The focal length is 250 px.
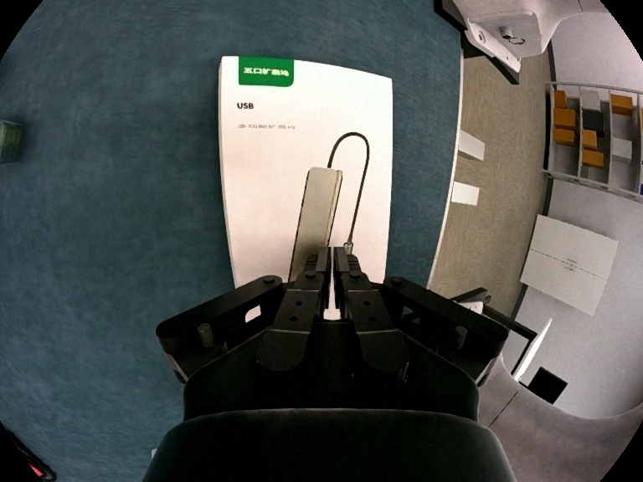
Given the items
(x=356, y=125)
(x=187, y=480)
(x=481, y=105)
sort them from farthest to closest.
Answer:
1. (x=481, y=105)
2. (x=356, y=125)
3. (x=187, y=480)

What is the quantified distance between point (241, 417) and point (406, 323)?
0.098 meters

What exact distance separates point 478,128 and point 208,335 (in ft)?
6.129

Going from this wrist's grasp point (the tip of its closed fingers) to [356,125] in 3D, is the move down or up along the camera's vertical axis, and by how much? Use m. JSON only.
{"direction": "up", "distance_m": 0.087}

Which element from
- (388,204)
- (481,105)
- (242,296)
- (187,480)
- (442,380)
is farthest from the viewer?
(481,105)

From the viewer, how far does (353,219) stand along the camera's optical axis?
166 millimetres

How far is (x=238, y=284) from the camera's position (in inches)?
5.60

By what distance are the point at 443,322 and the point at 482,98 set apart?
6.335 ft

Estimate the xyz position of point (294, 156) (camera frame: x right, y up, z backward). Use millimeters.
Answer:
(-15, 47, -135)

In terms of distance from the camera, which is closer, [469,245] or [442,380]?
[442,380]

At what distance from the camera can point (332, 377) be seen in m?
0.060

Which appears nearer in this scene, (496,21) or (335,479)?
(335,479)

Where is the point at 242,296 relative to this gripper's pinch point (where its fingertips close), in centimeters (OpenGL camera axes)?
(-3.8, -0.7, 5.6)

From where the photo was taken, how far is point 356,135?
5.85 inches

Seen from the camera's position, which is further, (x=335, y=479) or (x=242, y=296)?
(x=242, y=296)

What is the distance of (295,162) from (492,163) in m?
2.001

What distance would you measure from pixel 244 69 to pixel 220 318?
0.120 m

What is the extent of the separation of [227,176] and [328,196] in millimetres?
61

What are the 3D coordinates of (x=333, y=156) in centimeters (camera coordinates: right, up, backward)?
(0.7, 5.0, -14.6)

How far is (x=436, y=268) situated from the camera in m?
1.524

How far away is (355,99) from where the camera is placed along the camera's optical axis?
0.460 feet

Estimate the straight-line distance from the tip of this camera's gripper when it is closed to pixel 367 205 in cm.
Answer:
4.9

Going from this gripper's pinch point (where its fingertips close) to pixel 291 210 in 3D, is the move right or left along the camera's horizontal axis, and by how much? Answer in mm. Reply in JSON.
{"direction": "left", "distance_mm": 24}

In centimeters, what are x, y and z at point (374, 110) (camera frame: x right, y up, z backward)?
(3.5, 8.6, -14.9)

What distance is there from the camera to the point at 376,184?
166 millimetres

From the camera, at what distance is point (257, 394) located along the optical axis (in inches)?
2.13

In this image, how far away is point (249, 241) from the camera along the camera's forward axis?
0.453ft
